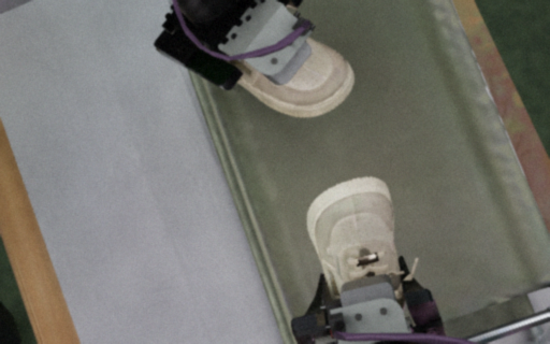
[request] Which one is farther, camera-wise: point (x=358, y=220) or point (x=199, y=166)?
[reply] point (x=199, y=166)
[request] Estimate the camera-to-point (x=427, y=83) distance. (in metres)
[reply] 1.41
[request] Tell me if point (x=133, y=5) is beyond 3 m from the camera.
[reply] no
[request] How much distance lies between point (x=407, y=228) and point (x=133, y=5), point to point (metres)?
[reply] 0.48
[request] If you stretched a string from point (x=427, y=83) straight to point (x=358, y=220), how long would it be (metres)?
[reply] 0.27
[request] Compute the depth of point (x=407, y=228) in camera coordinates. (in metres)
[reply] 1.37
